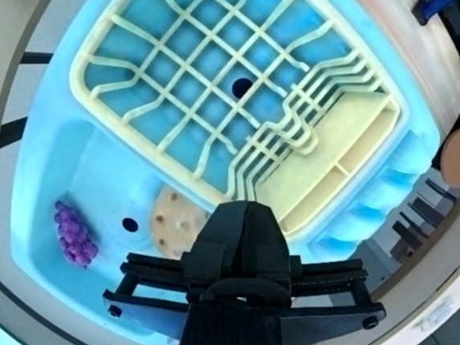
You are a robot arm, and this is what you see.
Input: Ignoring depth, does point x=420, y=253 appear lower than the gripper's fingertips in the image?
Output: Yes.
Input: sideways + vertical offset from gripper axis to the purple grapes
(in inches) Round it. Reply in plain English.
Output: 7 inches to the left and 2 inches down, roughly.
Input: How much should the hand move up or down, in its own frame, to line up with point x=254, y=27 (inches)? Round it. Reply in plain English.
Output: 4 inches up relative to the gripper axis.
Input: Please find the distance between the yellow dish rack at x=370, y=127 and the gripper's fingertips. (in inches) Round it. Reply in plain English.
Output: I'd put it at 4 inches.
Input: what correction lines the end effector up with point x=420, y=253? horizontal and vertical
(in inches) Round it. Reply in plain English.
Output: 7 inches to the right and 4 inches down, roughly.
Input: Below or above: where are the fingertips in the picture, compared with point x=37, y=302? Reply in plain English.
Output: The fingertips appear above point x=37, y=302 in the picture.
